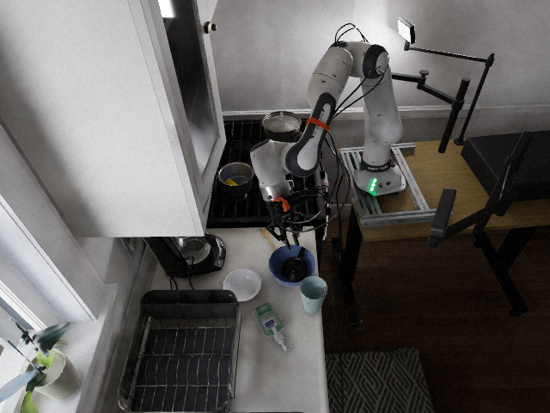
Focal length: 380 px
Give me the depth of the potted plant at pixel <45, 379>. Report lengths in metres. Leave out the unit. 0.85
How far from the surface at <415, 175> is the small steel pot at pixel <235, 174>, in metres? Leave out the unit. 0.86
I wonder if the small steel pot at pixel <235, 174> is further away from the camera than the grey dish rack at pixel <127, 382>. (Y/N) Y
